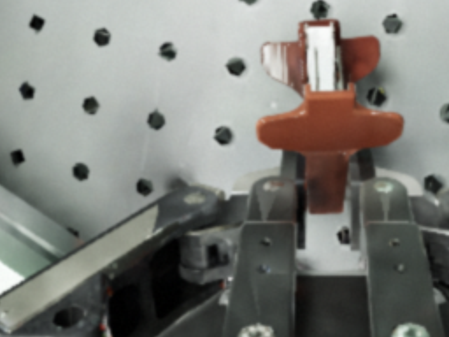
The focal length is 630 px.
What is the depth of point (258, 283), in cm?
11.5
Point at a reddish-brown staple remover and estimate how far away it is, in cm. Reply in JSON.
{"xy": [318, 137], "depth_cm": 16.5}
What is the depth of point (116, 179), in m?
0.233
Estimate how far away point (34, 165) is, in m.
0.236
